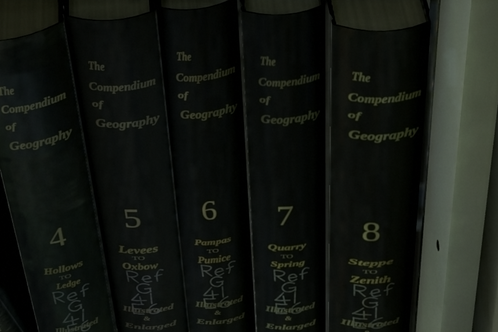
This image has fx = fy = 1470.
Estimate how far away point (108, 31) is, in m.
0.816
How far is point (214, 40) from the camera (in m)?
0.837
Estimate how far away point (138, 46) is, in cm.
82.8
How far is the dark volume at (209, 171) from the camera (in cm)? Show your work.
Actual size ≈ 4.6 cm
Opposite edges: (173, 174), (246, 169)
Size in the image = √((246 - 173)² + (174 - 169)²) = 73 px
Depth = focal length × actual size / size in the image = 1470 × 4.6 / 73 = 92.6 cm
